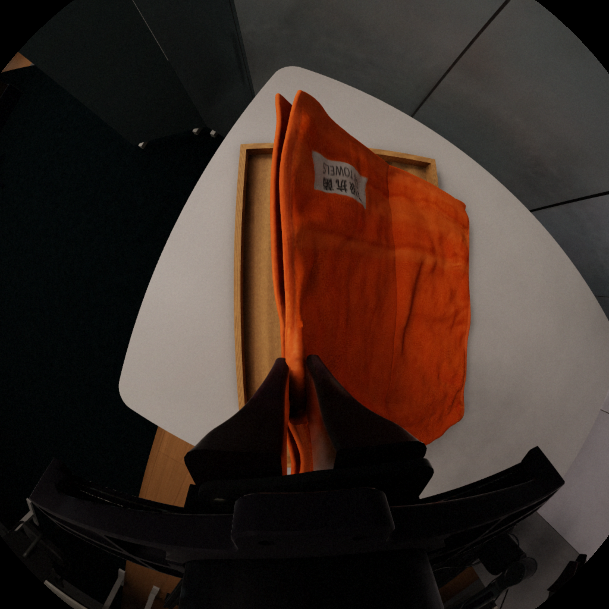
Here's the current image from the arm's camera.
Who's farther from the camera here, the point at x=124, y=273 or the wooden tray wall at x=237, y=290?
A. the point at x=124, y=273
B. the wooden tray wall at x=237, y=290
A
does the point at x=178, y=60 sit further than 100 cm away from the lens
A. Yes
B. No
B
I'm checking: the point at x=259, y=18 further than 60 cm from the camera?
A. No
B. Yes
A
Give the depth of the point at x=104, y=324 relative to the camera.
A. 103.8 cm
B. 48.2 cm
A
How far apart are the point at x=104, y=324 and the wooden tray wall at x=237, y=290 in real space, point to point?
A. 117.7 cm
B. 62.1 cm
A
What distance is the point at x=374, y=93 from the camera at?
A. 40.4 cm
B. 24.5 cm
A
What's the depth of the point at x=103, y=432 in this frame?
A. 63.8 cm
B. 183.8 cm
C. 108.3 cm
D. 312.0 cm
C
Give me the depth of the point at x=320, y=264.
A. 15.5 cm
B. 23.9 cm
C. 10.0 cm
A
